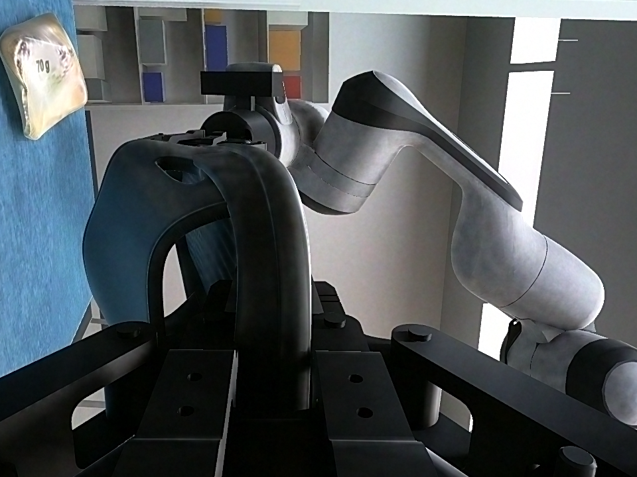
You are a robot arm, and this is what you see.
Query: Is the point at (282, 150) at less than 30 centimetres from the camera? Answer yes or no.
Result: no
Query: what is distance of the point at (137, 317) to the camera
[cm] No need to be exact. Leave out the unit.
Result: 16
Query: What is the depth value of the point at (308, 419) in cm? No need to be exact. Leave out the unit.
Result: 8
Query: Can you tell how far the point at (341, 387) is from the camera in cm? No need to be exact. Leave out the unit.
Result: 8
Query: Camera distance of the point at (572, 328) in cm? No need to be exact. Leave out the unit.
Result: 64
Query: What's the depth of the point at (93, 348) in this frame in cm? No need to be exact. Leave out the unit.
Result: 10
Query: So how far away from us is the point at (348, 398) in this picture in cm? No need to be exact. Leave out the unit.
Result: 8
